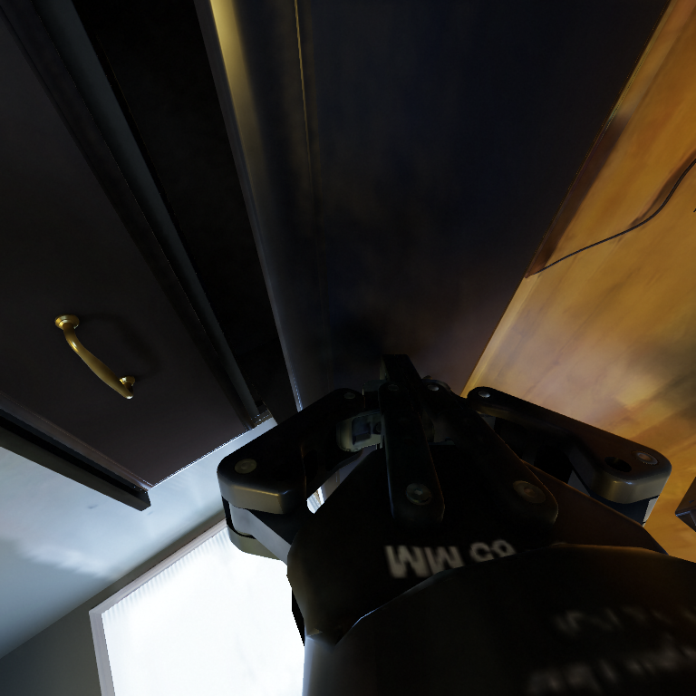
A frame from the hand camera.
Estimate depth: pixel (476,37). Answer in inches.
3 in
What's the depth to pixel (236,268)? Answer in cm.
52 cm
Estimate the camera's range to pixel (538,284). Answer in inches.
40 in
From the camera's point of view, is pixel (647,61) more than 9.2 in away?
yep
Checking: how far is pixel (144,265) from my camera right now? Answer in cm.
29 cm
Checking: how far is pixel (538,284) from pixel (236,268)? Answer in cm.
94 cm
